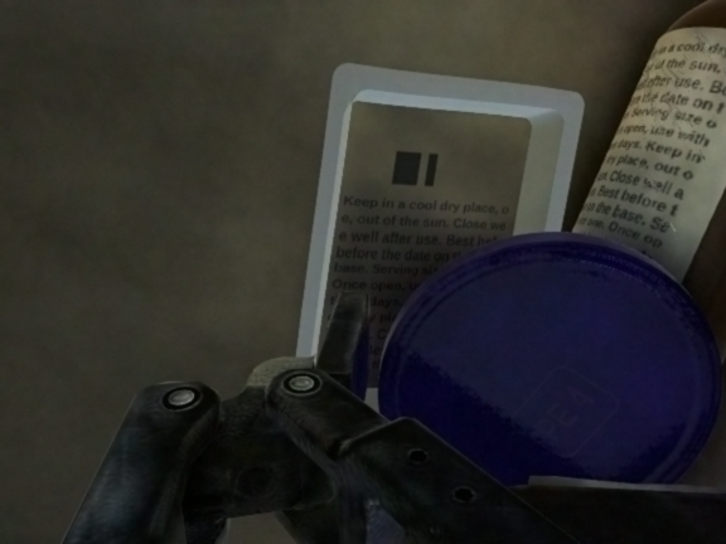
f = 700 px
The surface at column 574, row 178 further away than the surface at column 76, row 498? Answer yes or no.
Yes.
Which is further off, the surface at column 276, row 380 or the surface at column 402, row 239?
surface at column 402, row 239
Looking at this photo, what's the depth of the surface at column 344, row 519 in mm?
99
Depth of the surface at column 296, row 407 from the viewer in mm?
108
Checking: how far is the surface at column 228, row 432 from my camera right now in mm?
111
